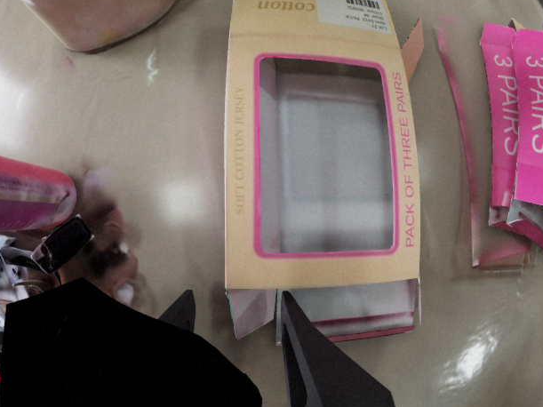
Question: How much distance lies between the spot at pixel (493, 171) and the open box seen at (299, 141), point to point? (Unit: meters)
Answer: I get 0.168 meters.

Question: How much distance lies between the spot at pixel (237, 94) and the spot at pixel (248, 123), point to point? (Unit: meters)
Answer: I get 0.015 meters.

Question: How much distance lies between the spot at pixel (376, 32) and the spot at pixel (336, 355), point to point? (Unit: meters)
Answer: I get 0.152 meters.

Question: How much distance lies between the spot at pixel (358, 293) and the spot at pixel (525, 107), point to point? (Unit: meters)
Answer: I get 0.198 meters.

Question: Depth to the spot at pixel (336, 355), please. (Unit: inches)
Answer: Approximately 2.9 inches.

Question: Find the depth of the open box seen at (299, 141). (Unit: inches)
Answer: 4.5 inches, roughly.

